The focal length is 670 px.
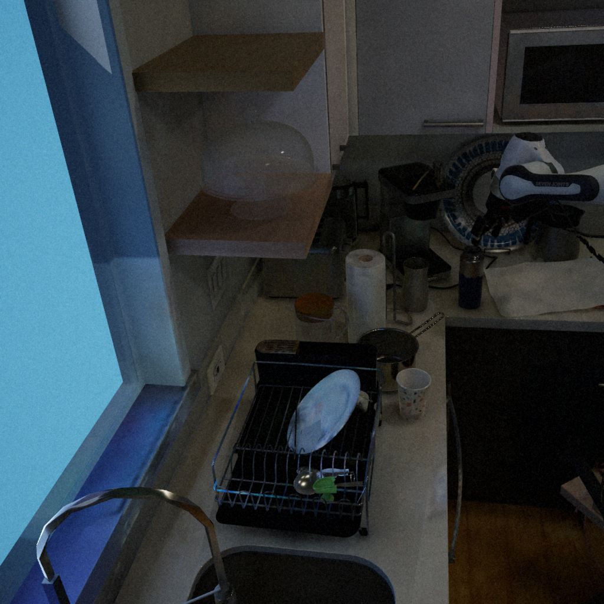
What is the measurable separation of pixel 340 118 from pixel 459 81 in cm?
38.8

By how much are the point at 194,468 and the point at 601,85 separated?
1.565 meters

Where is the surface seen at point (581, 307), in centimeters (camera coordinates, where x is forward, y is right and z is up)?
(206.1, 86.3, -1.7)

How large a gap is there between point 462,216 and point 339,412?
1.231m

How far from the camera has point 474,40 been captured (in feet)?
6.337

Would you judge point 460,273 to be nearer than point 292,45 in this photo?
No

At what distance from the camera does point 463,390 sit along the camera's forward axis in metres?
2.257

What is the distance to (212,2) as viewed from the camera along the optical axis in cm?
159.3

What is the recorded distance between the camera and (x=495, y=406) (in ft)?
7.451

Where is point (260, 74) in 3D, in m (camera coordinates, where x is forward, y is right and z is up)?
(1.241, -0.077, 0.424)

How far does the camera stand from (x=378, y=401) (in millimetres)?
1523

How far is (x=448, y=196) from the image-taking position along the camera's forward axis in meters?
2.132

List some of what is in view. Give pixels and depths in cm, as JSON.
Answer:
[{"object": "glass cake cover", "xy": [247, 169], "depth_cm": 140.3}, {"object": "white sheet", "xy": [526, 296], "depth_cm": 215.9}, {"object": "bottle", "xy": [467, 279], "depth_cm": 206.6}]

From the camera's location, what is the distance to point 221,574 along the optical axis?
0.982m

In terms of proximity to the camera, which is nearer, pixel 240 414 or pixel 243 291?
pixel 240 414

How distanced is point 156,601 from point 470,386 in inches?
51.49

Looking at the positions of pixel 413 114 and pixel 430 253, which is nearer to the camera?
pixel 413 114

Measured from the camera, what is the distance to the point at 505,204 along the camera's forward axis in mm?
1820
